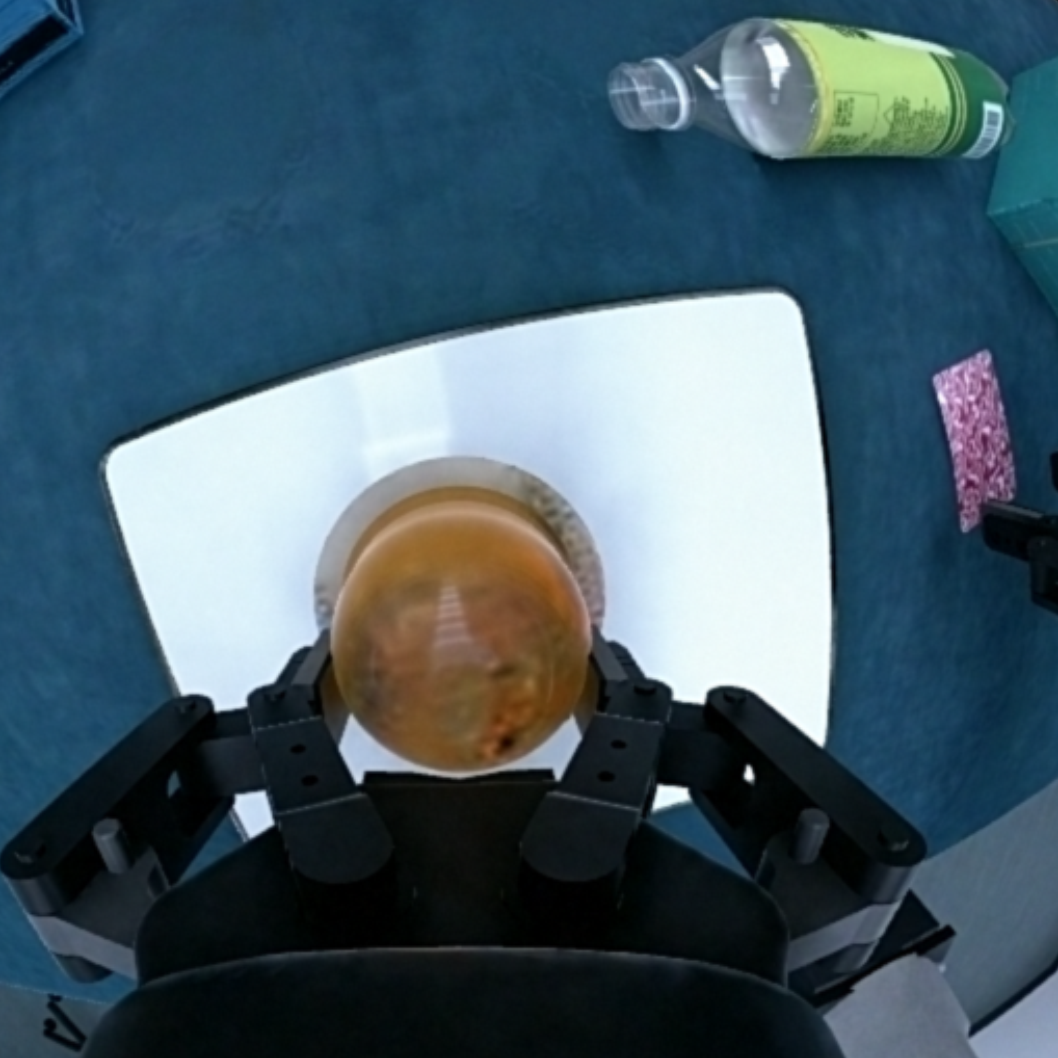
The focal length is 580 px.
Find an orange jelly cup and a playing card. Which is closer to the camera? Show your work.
Orange jelly cup: pixel (416, 591), depth ≈ 11.7 cm
Playing card: pixel (975, 418), depth ≈ 20.5 cm
Depths: 11.7 < 20.5
Closer: orange jelly cup
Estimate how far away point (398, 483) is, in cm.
16.0
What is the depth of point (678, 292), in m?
0.19
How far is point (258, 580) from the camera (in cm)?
21.1
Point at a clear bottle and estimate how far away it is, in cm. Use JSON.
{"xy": [782, 104], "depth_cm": 12.5}
